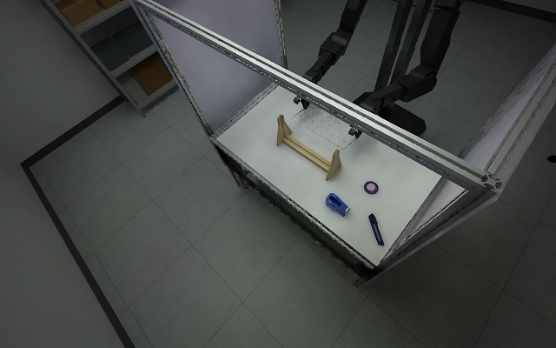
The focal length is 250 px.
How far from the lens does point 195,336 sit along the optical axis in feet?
5.557

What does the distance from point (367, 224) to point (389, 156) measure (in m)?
0.405

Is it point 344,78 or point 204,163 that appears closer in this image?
point 204,163

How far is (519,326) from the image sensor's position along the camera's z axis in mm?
1513

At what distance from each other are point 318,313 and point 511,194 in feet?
5.549

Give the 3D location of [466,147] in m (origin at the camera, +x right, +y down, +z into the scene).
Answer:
(0.889, -0.125, 1.188)

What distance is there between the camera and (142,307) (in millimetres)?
1823

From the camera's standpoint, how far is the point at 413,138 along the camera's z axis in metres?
0.475

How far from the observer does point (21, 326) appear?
118.8cm

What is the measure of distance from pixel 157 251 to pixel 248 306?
0.858 meters

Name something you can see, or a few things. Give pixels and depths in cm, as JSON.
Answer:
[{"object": "blue tape dispenser", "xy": [334, 199], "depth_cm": 120.6}, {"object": "dark purple utility knife", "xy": [378, 237], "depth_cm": 112.3}]

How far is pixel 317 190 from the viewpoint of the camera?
1.279 metres

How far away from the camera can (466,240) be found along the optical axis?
5.847 feet

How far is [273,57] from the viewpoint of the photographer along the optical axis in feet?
5.421

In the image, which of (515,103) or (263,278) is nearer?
(515,103)

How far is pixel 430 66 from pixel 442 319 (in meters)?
1.497

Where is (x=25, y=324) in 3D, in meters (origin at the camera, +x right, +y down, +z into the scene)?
(-1.212, 0.724, 1.213)

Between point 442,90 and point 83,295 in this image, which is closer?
point 83,295
